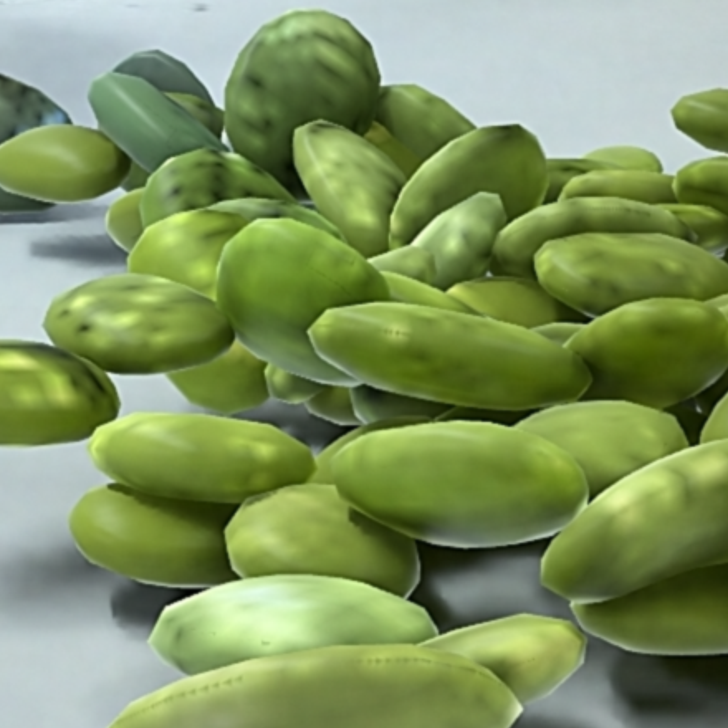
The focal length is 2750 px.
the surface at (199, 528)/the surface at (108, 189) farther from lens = The surface at (108, 189).
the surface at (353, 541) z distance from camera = 234mm.
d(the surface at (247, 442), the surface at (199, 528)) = 9mm.
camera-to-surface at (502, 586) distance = 249mm.
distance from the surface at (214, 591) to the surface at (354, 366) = 37mm.
